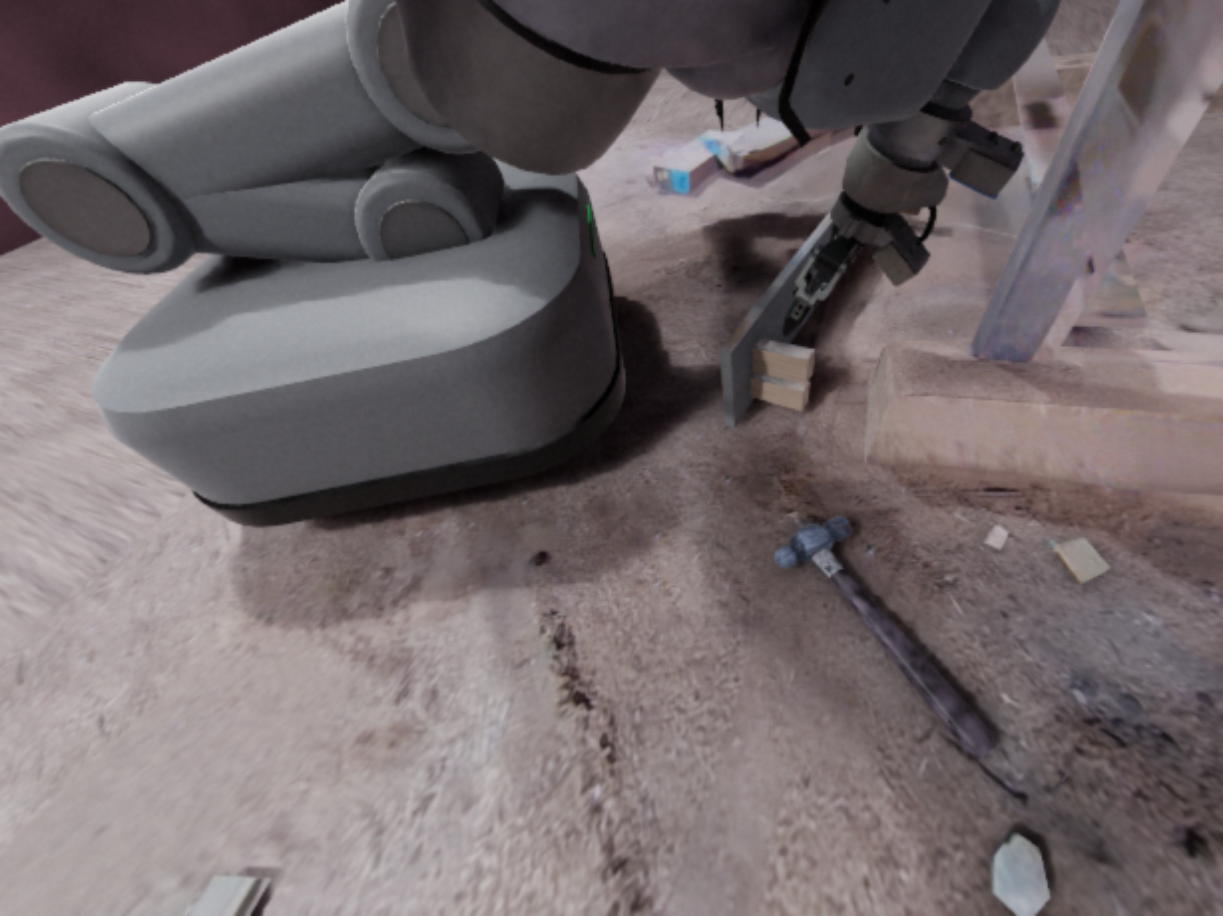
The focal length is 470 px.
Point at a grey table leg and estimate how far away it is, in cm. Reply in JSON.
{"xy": [1068, 228], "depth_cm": 42.3}
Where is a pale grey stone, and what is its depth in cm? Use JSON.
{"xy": [1024, 885], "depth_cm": 34.2}
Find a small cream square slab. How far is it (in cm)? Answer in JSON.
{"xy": [1086, 556], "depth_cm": 48.9}
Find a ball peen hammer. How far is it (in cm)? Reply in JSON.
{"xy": [811, 542], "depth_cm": 52.2}
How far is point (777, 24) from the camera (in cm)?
18.4
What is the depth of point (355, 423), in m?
0.50
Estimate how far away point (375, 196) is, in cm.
52.1
